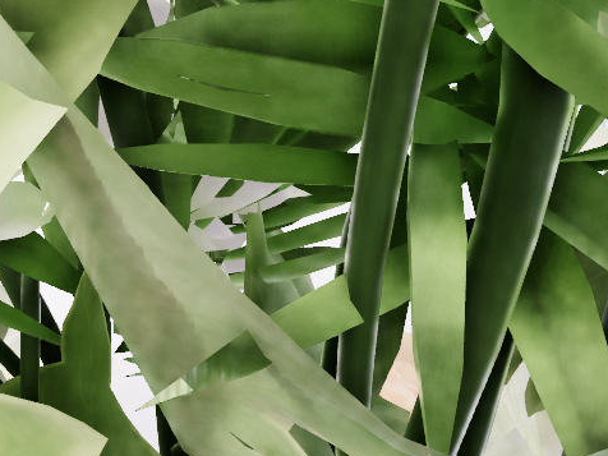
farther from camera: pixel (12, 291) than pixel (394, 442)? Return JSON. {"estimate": true}
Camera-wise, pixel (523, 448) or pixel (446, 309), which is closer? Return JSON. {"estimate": "pixel (446, 309)"}
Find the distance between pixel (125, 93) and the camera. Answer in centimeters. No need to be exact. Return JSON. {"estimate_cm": 4}
